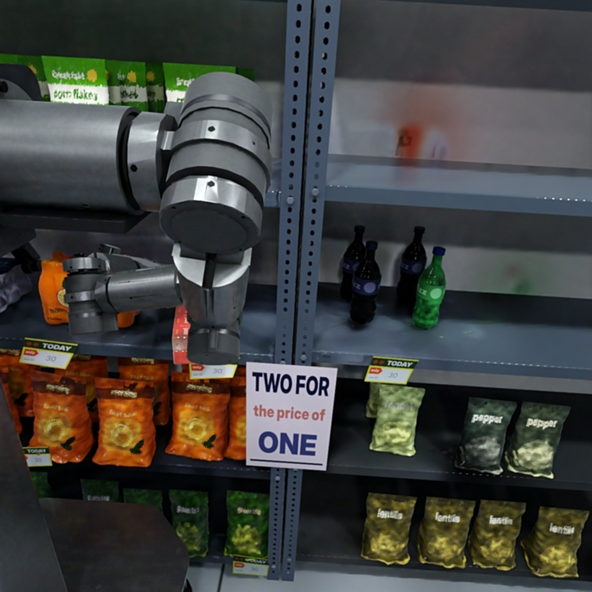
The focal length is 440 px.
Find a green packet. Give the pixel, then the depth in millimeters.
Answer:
[188,529], 1338 millimeters

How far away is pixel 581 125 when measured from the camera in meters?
1.147

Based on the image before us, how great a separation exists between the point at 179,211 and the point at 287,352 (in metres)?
0.664

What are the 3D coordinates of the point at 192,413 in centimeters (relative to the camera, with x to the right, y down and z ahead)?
(-28.4, 32.3, 120.6)

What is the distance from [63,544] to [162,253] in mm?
797

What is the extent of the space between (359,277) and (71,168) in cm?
77.4

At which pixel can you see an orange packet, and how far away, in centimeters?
(199, 441), 120.7 centimeters

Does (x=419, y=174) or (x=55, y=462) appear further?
(x=55, y=462)

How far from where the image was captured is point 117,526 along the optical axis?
3.578 feet

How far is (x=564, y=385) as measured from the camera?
4.967ft

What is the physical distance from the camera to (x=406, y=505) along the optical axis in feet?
4.311

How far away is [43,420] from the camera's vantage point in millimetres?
1181

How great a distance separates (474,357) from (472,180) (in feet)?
1.309

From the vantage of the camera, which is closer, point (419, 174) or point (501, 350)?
point (419, 174)

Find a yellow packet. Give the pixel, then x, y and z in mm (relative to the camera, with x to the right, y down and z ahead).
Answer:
(447,529), at (452, 701, 1318)

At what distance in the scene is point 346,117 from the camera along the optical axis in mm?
1161

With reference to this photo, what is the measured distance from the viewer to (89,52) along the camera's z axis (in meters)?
1.117

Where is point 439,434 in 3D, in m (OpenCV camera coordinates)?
(0.420, 0.405, 1.290)

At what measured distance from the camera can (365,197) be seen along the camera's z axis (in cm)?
84.5
